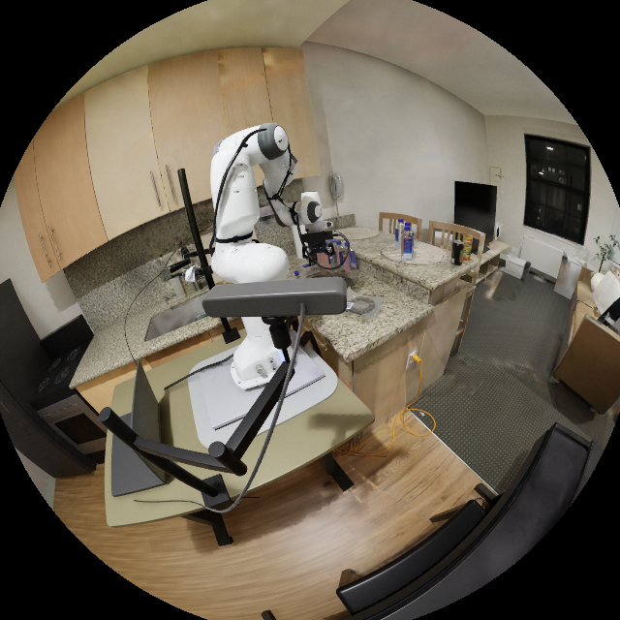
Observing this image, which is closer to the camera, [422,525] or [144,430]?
[144,430]

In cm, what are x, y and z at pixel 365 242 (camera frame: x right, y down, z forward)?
(36.8, -44.5, 141.1)

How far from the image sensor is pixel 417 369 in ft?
3.817

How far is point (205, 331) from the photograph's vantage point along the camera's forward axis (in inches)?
41.77

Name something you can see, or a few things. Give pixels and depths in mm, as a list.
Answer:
- cabinet door [122, 172]: 738 mm
- round woven placemat [420, 251]: 1163 mm

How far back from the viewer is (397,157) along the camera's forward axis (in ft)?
5.907

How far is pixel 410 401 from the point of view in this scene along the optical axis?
1.369 metres

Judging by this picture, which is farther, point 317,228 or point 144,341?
point 144,341

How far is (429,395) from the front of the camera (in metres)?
1.411

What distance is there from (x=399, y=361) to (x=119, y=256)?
1.869 metres

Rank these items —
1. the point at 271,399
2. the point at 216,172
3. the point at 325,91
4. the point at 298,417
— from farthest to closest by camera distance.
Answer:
1. the point at 325,91
2. the point at 298,417
3. the point at 216,172
4. the point at 271,399

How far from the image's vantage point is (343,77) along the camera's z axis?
3.911 feet

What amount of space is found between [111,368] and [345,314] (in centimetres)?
126.9

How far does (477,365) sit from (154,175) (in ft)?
8.634

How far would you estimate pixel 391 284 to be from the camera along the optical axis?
110.5 cm

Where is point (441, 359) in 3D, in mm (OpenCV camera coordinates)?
(887, 337, 1316)

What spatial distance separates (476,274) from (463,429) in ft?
3.510

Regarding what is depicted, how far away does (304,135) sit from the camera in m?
1.103
